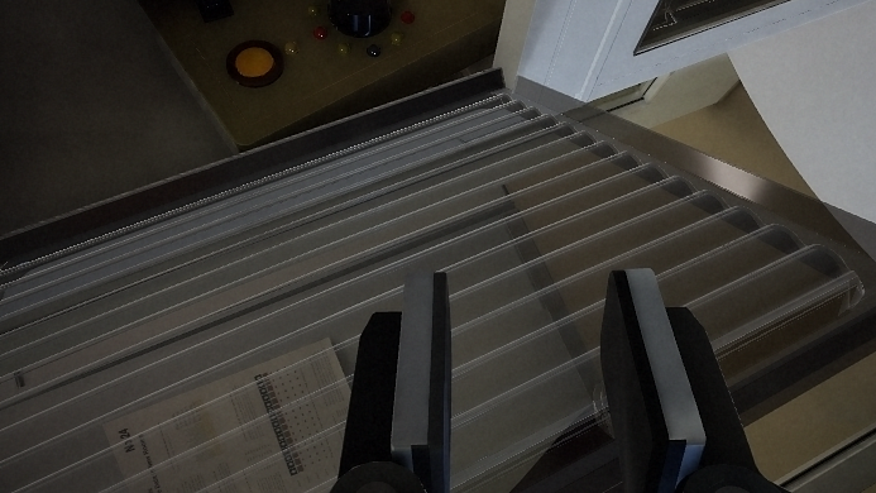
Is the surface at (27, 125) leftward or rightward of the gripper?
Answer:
Looks like left.
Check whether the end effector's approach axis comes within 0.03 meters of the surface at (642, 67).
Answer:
Nope
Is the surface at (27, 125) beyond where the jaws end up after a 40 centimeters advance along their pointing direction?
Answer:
Nope
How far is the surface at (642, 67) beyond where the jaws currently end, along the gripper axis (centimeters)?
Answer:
21.8 centimeters ahead.
